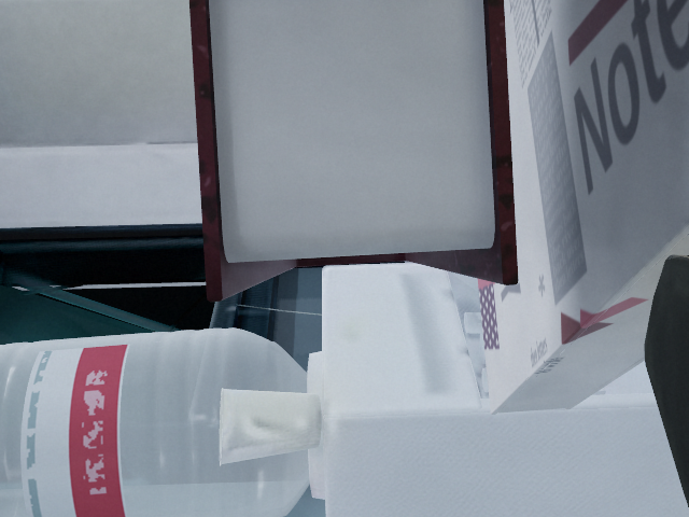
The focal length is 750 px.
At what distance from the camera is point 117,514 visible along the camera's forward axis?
812mm

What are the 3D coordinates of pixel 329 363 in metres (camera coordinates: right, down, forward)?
(-0.016, 0.117, 0.833)

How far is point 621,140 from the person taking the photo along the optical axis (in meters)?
0.191

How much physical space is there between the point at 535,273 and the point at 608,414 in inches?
21.60

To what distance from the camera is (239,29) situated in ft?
0.333

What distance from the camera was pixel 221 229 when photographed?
0.101m

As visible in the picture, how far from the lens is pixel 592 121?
8.36 inches

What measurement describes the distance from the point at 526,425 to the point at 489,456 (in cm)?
5.3

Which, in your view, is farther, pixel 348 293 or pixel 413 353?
pixel 348 293

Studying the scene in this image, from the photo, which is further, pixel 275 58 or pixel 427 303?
pixel 427 303

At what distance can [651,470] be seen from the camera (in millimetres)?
800

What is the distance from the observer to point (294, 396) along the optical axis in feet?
2.582

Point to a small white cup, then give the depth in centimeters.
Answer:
[251, 419], 75.3 centimeters

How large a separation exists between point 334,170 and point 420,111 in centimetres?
1.4

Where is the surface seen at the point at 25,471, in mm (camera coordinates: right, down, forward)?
(-341, 227, 799)

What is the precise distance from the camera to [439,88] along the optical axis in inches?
4.01

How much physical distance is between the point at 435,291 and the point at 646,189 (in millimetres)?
775

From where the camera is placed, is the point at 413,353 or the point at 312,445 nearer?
the point at 312,445
